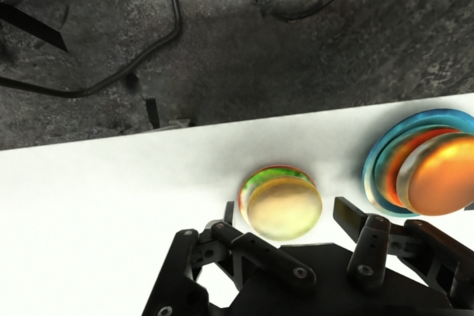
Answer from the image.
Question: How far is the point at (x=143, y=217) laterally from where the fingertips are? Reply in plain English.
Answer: It comes to 13.5cm left.

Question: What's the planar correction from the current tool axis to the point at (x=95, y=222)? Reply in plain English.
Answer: It's 18.3cm left and 2.2cm down.

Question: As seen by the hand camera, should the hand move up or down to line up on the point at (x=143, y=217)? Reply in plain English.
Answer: Down, toward the point at (x=143, y=217).

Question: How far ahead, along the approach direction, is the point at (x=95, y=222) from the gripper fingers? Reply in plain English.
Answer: Around 0.7cm to go.

